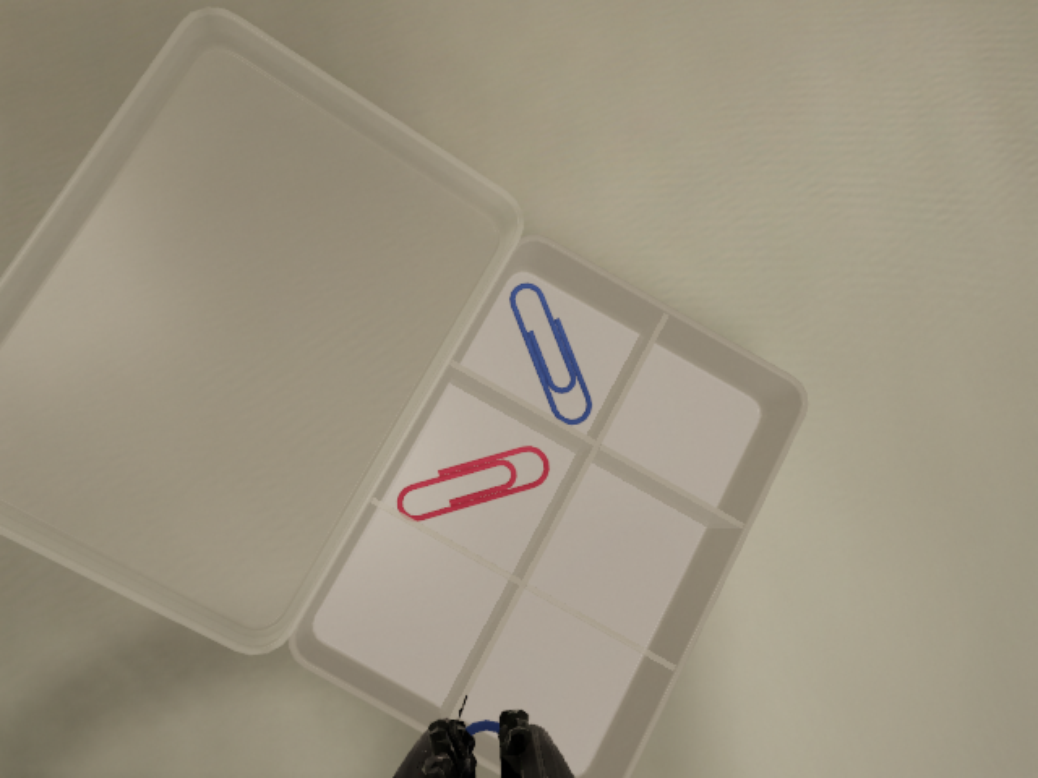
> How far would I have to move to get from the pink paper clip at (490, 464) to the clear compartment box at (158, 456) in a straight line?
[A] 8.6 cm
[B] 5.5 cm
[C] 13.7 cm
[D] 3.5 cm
B
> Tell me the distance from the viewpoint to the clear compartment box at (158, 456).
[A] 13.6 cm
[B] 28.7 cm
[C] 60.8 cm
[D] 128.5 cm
A
